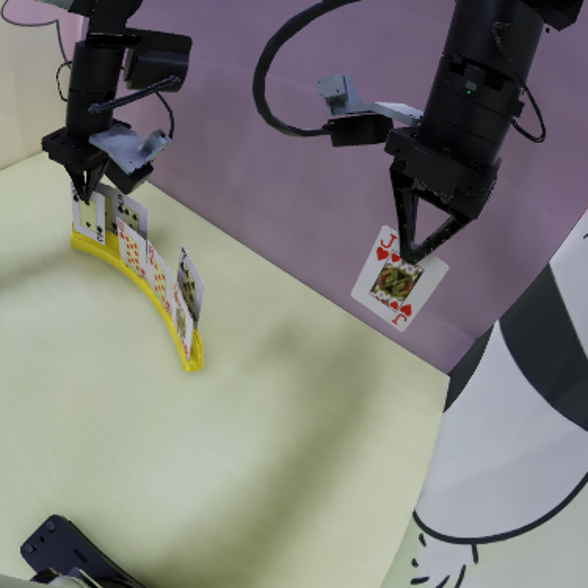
Guess how far the yellow card rack located at <77, 239> is from the lens. -> 38.0 centimetres from the camera.
Estimate how far from the lens the surface at <262, 555> is. -> The camera is 22.3 centimetres from the surface at <262, 555>.
depth from camera for the surface at <113, 314> -> 34.9 centimetres, roughly.
Kindly provide the distance between the surface at <184, 284> and the yellow card rack located at <77, 239>. -> ~23.1 centimetres
Can you tell how far the surface at <184, 284> is from the camera? -> Maybe 32.3 centimetres.
The surface at <101, 135> — depth? -> 24.4 centimetres.
Give the depth of the surface at <217, 560> relative to the camera. -> The depth is 20.8 centimetres.
What's the spatial distance between the surface at <101, 135> and the surface at <217, 560>? -> I get 44.5 centimetres.
